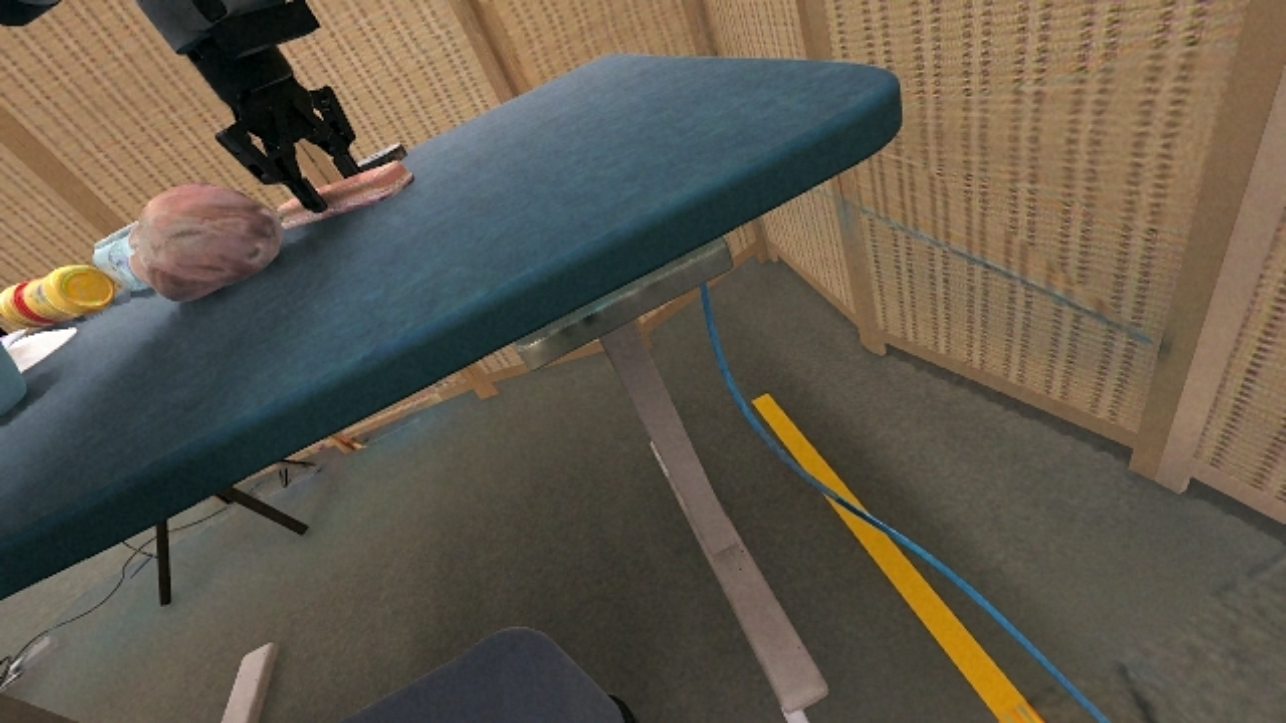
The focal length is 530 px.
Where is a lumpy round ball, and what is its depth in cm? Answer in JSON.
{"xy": [201, 229], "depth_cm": 46.7}
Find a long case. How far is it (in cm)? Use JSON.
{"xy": [378, 175], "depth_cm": 54.7}
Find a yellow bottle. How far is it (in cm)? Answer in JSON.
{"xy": [43, 294], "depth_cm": 67.1}
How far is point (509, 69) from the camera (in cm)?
111.0
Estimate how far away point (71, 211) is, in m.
1.21
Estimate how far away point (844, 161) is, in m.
0.27
